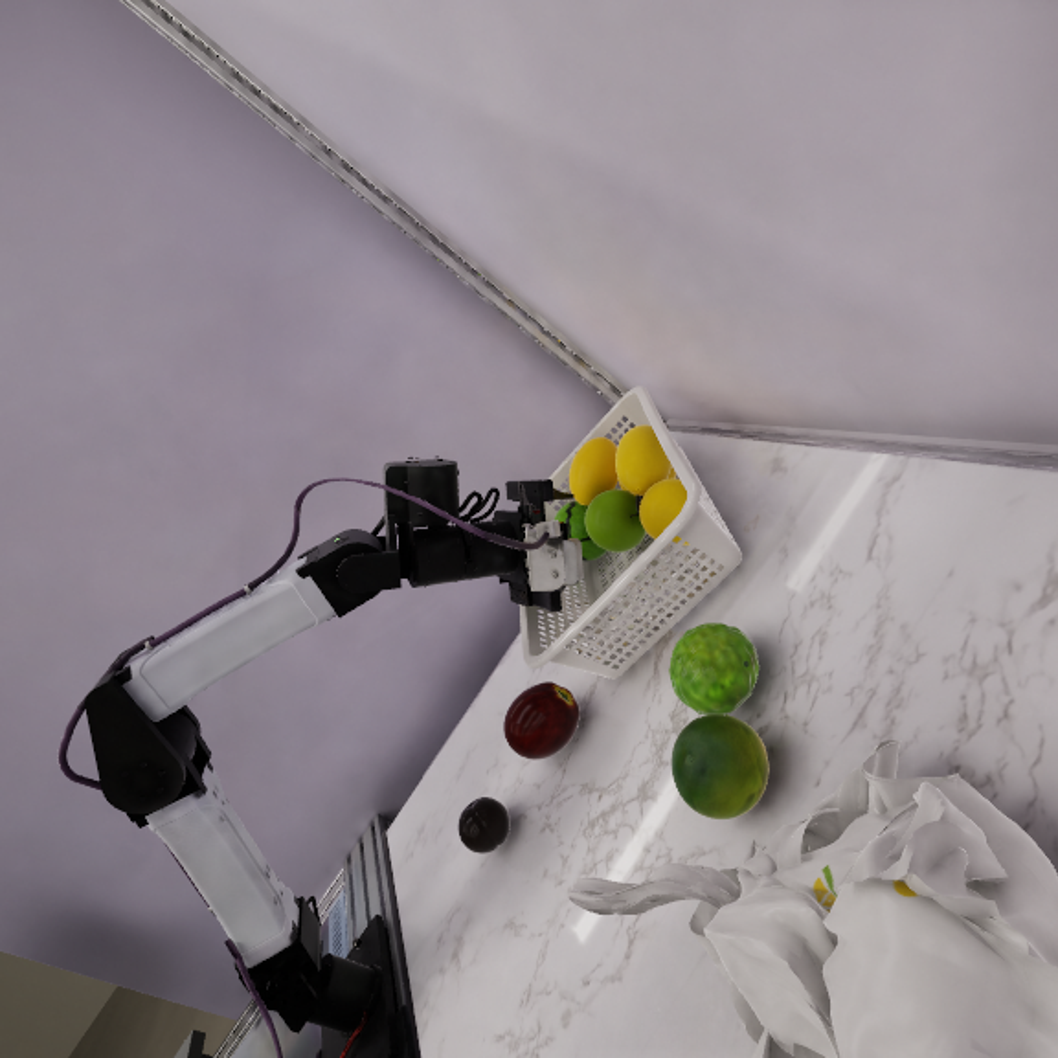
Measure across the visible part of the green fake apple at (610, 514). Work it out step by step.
Physical span ≈ 7.7 cm
Opposite edges: (604, 492), (622, 552)
Apparent span = √((622 - 604)² + (552 - 492)²) = 63 px
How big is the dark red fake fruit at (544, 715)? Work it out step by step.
Physical span ≈ 8.4 cm
Opposite edges: (519, 754), (564, 687)
Apparent span = √((564 - 519)² + (754 - 687)²) = 81 px
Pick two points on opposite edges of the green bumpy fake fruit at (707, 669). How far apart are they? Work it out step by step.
Physical span ≈ 7.2 cm
Opposite edges: (669, 669), (758, 669)
Apparent span = 758 - 669 = 89 px
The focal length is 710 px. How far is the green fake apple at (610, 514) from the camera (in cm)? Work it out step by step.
Distance = focal length × physical span / apparent span = 710 × 7.7 / 63 = 86.8 cm
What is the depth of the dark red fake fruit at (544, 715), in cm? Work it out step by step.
Distance = focal length × physical span / apparent span = 710 × 8.4 / 81 = 73.6 cm
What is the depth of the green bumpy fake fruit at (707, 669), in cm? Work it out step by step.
Distance = focal length × physical span / apparent span = 710 × 7.2 / 89 = 57.4 cm
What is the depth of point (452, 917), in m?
0.762
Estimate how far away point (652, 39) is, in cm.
39.6
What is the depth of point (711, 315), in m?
0.662
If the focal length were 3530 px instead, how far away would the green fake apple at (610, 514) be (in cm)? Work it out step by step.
Distance = focal length × physical span / apparent span = 3530 × 7.7 / 63 = 431.4 cm
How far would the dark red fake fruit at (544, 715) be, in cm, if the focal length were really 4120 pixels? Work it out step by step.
Distance = focal length × physical span / apparent span = 4120 × 8.4 / 81 = 427.3 cm
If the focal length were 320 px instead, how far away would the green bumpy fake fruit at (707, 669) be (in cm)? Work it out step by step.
Distance = focal length × physical span / apparent span = 320 × 7.2 / 89 = 25.9 cm
